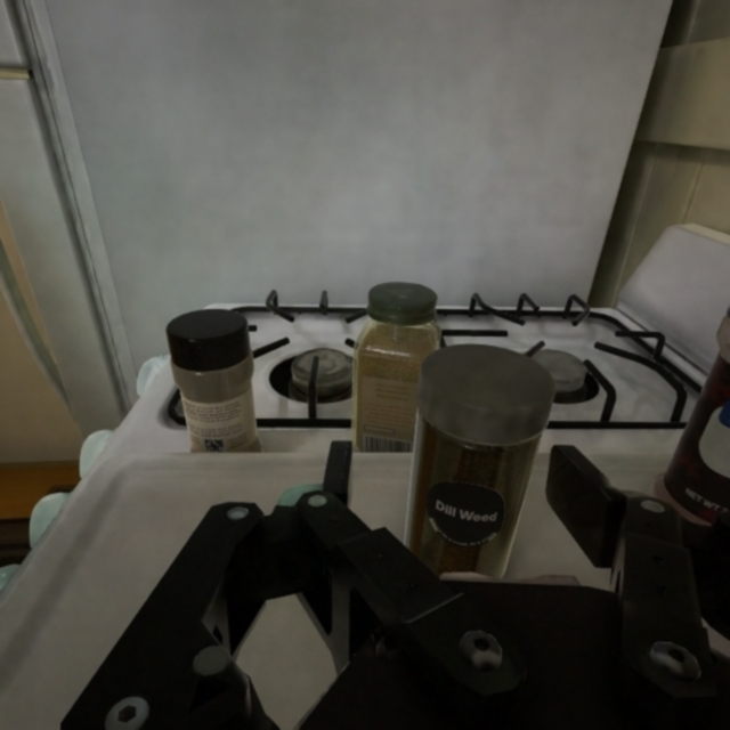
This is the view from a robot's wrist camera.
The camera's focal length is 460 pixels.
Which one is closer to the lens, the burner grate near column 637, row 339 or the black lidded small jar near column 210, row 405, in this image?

The black lidded small jar is closer to the camera.

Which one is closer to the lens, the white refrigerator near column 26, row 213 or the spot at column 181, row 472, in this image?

The spot at column 181, row 472 is closer to the camera.

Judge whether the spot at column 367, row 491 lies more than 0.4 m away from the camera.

no

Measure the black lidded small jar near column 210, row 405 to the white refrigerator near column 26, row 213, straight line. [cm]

It's about 45.0 cm.

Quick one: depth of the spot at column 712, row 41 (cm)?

Looks like 48.6 cm.

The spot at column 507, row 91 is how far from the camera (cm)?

50.4 cm or so.

